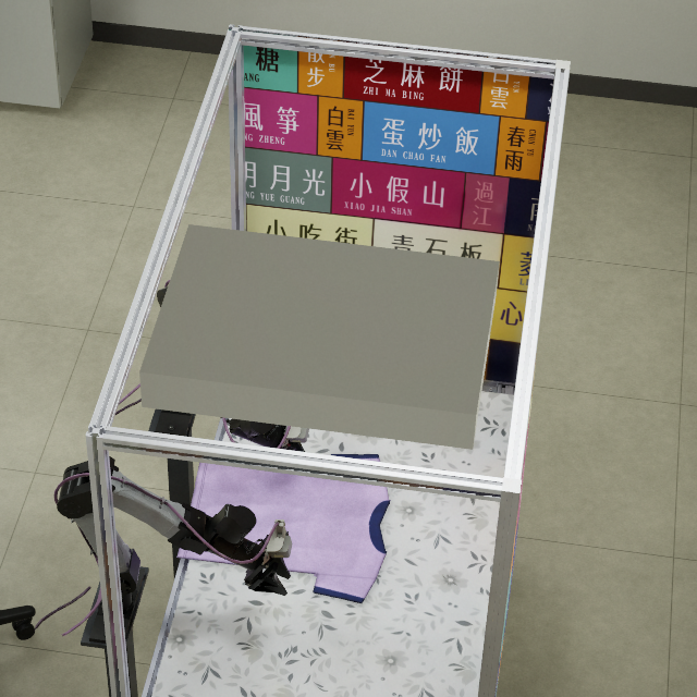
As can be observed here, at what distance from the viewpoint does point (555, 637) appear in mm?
5148

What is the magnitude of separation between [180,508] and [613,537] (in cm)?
176.3

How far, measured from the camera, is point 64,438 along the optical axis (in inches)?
221.57

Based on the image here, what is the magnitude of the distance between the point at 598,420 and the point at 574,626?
77.5 cm

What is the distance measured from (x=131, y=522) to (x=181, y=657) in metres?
1.294

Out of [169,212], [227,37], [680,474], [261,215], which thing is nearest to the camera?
[169,212]

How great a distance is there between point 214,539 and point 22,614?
1.184 m

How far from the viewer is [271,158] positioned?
14.670 ft

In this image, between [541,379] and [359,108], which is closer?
[359,108]

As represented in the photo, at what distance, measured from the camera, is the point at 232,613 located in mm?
4232

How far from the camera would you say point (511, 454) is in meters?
3.329

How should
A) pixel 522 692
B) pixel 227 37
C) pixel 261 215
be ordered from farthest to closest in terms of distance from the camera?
pixel 522 692 > pixel 261 215 > pixel 227 37

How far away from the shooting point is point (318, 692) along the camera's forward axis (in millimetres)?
4088

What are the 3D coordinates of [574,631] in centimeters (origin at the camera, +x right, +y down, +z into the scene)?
(59.8, 74.7, 516.5)

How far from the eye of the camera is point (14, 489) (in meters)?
5.480

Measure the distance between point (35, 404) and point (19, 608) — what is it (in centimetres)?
84.5

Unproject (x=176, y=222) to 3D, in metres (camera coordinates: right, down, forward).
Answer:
(-0.330, -0.242, 3.759)

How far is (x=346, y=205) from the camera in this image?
453.3 cm

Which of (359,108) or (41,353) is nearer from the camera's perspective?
(359,108)

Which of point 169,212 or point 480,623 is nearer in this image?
point 169,212

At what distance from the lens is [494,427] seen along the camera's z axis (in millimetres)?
4660

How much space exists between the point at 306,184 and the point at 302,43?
41.4cm

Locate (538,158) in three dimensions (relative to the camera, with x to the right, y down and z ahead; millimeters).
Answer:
(424, -424, 4355)
